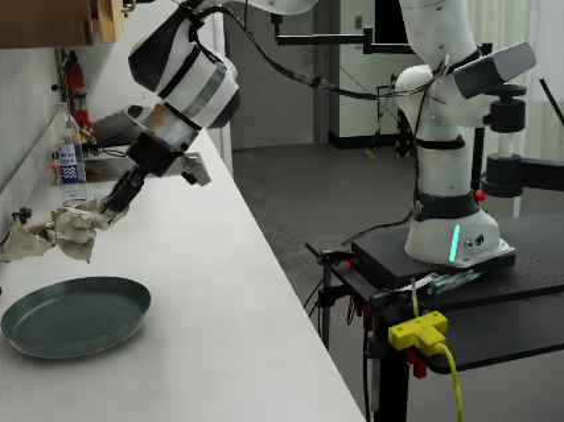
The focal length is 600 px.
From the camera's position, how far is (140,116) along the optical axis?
1026 millimetres

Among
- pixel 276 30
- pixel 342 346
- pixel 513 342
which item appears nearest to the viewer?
pixel 513 342

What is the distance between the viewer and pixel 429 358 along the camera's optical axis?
1.001m

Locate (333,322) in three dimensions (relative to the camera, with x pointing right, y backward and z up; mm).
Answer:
(240, -2767, -519)

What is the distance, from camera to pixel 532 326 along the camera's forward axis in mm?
1115

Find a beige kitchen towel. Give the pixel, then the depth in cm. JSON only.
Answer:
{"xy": [48, 227], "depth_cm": 97.5}

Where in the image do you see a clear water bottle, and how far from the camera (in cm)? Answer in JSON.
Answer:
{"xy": [66, 137], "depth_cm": 164.2}

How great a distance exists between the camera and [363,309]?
139.8 cm

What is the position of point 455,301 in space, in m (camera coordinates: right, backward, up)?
(0.340, -1.163, -0.178)

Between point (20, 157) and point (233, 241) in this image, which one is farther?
point (20, 157)

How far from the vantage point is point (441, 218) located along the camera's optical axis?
1198mm

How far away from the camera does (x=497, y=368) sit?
2386mm

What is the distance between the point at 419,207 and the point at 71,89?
185.5 cm

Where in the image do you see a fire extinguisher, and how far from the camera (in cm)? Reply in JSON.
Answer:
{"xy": [77, 94], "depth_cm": 256.9}

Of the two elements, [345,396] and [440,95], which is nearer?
[345,396]

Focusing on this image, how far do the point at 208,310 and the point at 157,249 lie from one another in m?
0.336

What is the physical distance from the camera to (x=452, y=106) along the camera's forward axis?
43.15 inches

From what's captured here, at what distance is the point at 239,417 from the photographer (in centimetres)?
83.1

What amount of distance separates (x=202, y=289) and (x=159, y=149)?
0.334m

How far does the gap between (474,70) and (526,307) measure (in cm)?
81.9

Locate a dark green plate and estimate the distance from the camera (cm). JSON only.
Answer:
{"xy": [56, 313], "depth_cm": 111.2}
